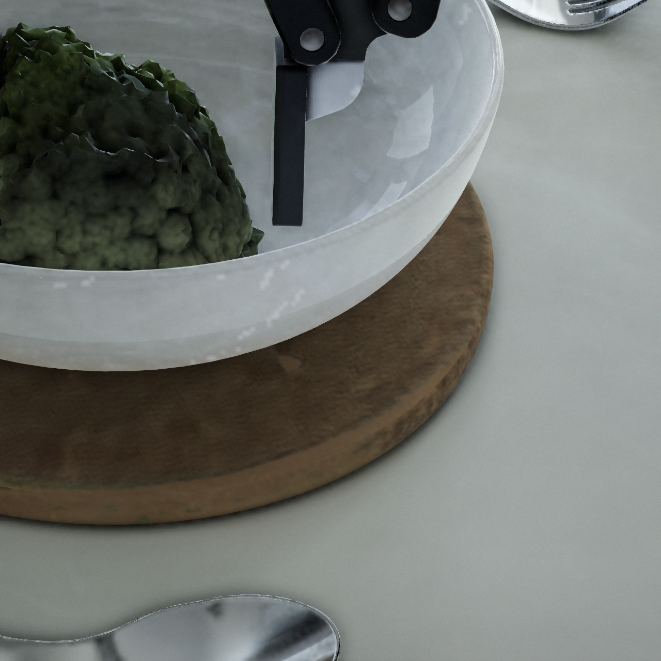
Comparing the spot at (524, 144) and the spot at (559, 357), the smaller distance from the camera belongs to the spot at (559, 357).
The camera is separated from the spot at (157, 598) by 0.375 meters.
The spot at (559, 357) and the spot at (157, 598) sit about 0.120 meters from each other.
